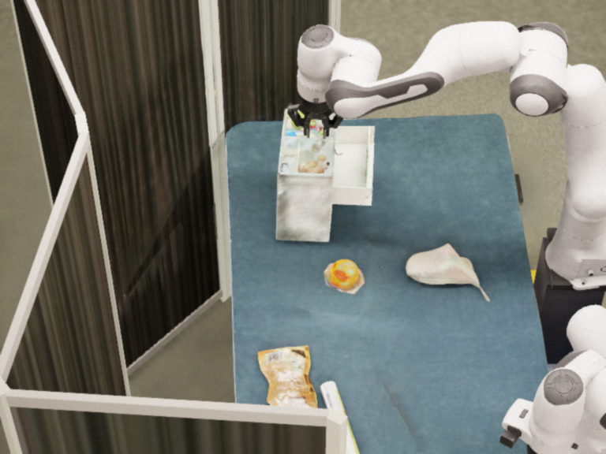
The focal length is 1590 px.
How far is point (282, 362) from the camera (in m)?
3.591
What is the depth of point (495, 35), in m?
3.243
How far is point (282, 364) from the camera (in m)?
3.589
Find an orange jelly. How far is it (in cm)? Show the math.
Position in the image: (343, 273)
Opposite edges: (326, 268), (364, 283)
Span in pixels = √((364 − 326)² + (283 − 268)²) = 41 px
Physical span ≈ 9.8 cm
Distance = focal length × physical span / span in pixels = 1590 × 9.8 / 41 = 380.0 cm
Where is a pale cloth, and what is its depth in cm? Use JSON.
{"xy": [437, 266], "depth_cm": 373.5}
